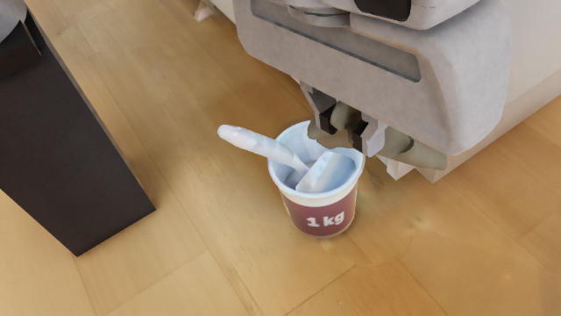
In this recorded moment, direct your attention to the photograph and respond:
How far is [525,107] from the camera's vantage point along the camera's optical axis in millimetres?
739

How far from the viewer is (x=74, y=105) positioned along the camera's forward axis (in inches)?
21.50

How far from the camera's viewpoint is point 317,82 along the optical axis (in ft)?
0.984

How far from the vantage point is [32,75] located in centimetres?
49.4

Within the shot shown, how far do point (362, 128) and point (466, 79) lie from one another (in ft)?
0.376

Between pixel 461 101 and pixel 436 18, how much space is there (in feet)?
0.143

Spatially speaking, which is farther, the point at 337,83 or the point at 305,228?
the point at 305,228

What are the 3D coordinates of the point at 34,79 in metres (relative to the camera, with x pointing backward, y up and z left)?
(-0.498, 0.085, 0.268)

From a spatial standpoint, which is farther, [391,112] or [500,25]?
[391,112]

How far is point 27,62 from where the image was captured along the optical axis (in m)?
0.467

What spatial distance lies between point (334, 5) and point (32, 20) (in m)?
0.434

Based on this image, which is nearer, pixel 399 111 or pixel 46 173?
pixel 399 111

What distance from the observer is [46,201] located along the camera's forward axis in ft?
2.014

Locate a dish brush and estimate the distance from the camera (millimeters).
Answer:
[279,151], 590 millimeters

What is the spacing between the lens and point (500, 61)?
222mm

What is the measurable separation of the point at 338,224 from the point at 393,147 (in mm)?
325

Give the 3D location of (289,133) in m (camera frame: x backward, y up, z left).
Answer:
(-0.641, 0.034, -0.013)

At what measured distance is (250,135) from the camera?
0.553 m
